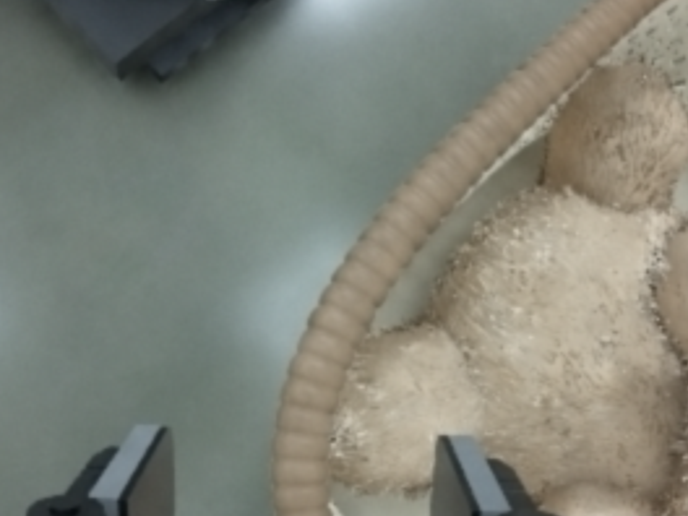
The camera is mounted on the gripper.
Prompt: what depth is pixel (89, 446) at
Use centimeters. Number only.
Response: 30.7

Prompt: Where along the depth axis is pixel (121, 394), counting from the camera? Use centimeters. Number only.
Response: 31.2

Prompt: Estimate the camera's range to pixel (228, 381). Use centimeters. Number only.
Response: 32.2

